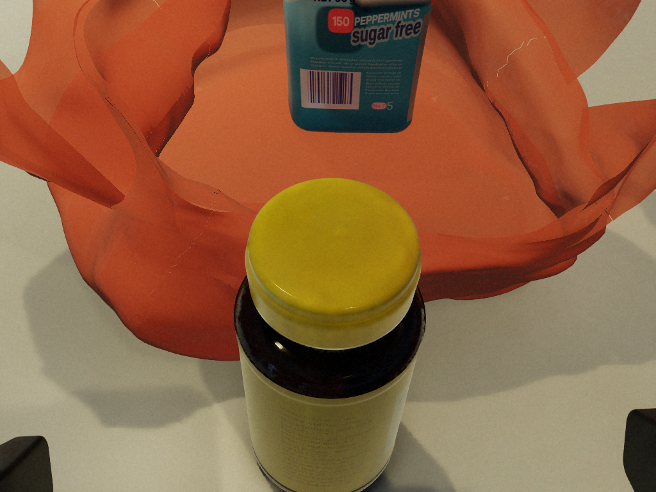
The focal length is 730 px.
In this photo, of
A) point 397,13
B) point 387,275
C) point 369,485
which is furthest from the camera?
point 397,13

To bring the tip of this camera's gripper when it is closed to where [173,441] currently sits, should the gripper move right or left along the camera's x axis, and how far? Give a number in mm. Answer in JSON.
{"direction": "left", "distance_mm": 55}

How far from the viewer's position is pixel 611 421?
260 millimetres

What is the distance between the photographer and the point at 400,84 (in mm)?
312

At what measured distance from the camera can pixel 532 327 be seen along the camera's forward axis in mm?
282

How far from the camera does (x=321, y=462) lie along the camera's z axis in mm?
209

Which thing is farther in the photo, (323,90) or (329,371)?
(323,90)

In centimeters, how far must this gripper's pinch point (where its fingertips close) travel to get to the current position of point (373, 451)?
10.8

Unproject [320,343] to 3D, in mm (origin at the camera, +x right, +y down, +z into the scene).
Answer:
(-2, 22, 164)

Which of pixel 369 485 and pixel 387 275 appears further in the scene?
pixel 369 485

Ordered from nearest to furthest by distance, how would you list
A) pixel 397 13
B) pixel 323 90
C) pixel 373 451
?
pixel 373 451 < pixel 397 13 < pixel 323 90

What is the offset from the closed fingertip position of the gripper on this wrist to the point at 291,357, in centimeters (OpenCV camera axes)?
(-1.1, -0.5, 6.7)

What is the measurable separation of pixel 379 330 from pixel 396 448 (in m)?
0.10

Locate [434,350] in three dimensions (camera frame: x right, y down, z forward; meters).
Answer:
(0.040, 0.039, 0.275)

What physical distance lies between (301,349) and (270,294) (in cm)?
2.2

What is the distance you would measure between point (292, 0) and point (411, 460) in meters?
0.17

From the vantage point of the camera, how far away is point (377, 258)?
163 mm

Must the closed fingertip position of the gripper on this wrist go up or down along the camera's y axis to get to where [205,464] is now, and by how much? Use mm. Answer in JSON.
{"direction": "down", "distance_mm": 41}

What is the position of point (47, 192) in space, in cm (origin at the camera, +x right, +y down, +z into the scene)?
(-12.1, -2.3, 31.6)

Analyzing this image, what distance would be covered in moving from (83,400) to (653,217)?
0.800ft

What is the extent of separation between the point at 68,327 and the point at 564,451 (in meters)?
0.18

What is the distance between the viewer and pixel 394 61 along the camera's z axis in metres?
0.30

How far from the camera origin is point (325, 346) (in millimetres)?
165

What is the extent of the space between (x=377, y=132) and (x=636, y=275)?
12.8 centimetres

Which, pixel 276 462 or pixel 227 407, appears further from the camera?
pixel 227 407

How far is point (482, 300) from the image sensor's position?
0.29 meters

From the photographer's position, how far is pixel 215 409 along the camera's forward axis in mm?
258
